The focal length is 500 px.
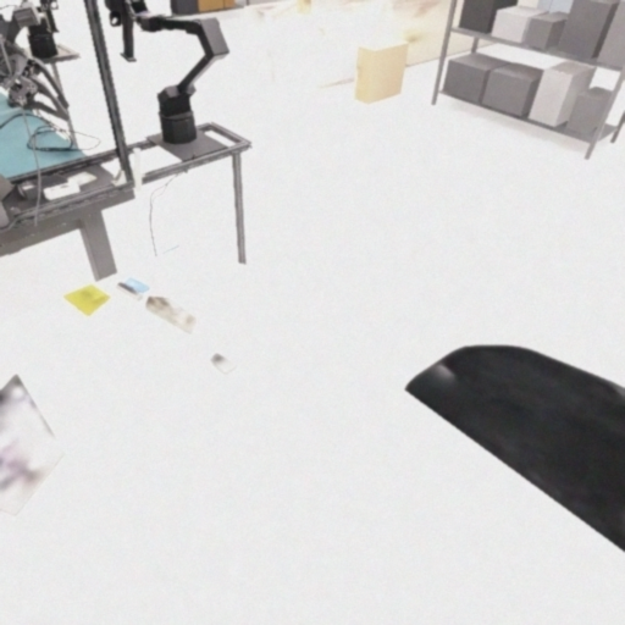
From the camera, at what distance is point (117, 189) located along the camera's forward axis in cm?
115.2

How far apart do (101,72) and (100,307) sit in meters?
0.479

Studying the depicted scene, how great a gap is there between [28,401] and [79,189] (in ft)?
1.992

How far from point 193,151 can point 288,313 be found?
635 mm

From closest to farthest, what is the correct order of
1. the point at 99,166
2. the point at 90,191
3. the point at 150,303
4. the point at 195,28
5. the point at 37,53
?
1. the point at 150,303
2. the point at 195,28
3. the point at 90,191
4. the point at 99,166
5. the point at 37,53

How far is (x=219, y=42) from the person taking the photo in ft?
3.469

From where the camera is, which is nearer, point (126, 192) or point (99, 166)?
point (126, 192)

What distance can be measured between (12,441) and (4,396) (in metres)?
0.088

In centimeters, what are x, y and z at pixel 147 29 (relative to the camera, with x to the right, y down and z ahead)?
(-38.4, -65.5, 116.4)

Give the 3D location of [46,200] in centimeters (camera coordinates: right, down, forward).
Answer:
(-58.9, -24.8, 111.4)

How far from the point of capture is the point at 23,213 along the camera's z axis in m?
1.038

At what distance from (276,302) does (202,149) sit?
60.8cm

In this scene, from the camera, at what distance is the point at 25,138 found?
1.344 meters

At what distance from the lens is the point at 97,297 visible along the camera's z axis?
2.987 feet

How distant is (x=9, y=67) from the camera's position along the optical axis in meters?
0.876

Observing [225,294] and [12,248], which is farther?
[12,248]

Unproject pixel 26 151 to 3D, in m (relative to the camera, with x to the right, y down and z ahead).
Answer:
(-0.733, -0.411, 1.285)

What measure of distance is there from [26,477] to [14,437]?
72mm

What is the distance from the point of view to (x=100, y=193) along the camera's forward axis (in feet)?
3.679

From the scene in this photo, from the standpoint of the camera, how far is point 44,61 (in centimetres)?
181.5

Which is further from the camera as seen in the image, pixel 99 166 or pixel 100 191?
pixel 99 166

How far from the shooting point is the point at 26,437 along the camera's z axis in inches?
26.89

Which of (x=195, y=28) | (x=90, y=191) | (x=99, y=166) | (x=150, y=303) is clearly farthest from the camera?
(x=99, y=166)
